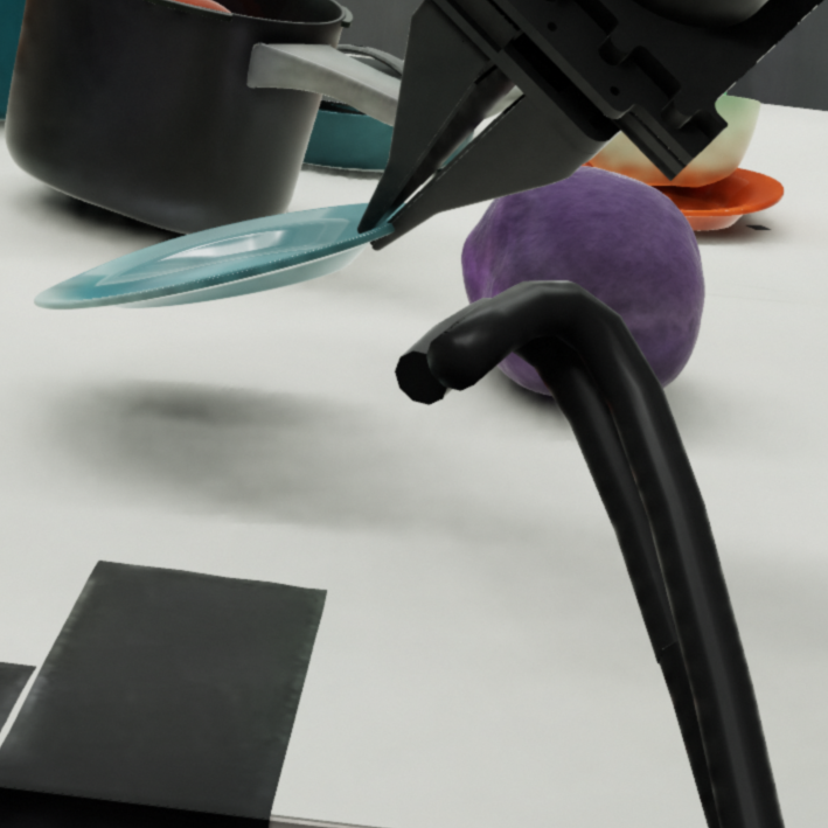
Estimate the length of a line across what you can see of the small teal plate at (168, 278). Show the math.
Actual size: about 9.6 cm
Edges: (33, 300), (394, 228)
Size in pixels = sqrt((394 - 33)^2 + (300 - 228)^2) = 368 px
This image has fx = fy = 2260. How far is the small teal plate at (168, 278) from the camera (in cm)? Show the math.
Distance = focal length * actual size / size in pixels = 2260 * 9.6 / 368 = 59.0 cm
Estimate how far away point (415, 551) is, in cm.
51.9
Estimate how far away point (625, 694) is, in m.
0.455
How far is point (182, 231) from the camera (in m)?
0.786
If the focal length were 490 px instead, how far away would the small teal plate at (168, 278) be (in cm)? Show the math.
Distance = focal length * actual size / size in pixels = 490 * 9.6 / 368 = 12.8 cm
